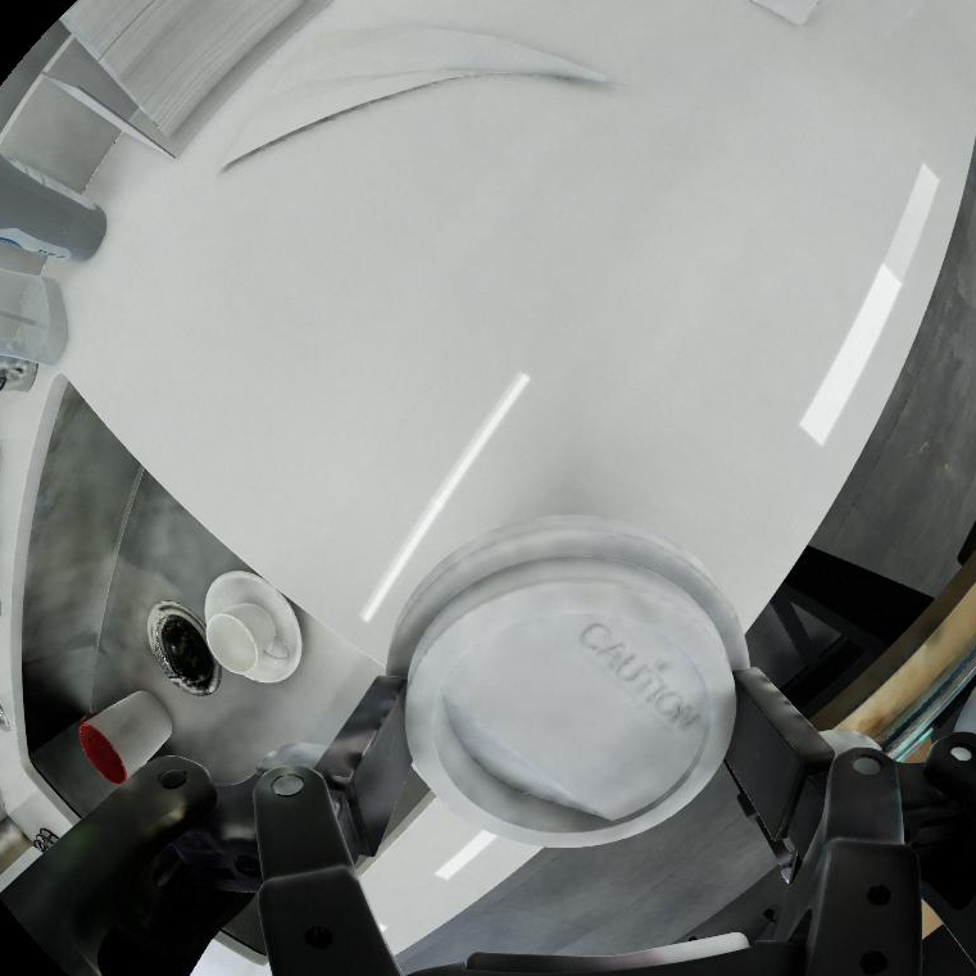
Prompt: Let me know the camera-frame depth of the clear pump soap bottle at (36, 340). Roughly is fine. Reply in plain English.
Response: Around 0.17m.

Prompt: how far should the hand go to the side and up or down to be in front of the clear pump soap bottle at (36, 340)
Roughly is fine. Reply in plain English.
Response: Roughly 0.36m left and 0.15m up.

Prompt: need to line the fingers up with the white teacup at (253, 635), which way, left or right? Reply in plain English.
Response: left

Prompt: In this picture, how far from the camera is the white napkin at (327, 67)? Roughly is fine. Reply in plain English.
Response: 0.19m from the camera.

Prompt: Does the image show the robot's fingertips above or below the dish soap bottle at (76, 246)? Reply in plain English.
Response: In the image, the robot's fingertips are below the dish soap bottle at (76, 246).

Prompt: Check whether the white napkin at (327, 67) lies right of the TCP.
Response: no

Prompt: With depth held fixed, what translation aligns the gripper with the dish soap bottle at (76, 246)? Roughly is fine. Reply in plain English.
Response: 0.33m left and 0.21m up, roughly.

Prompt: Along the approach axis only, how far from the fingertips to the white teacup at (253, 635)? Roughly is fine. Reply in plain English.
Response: Approx. 0.23m.

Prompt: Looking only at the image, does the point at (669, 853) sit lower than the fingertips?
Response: Yes.

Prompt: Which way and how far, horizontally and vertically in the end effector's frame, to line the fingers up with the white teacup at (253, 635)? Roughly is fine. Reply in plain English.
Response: Go 0.26m left and 0.10m down.

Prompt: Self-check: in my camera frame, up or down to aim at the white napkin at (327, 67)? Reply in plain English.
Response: Up, in its own frame.

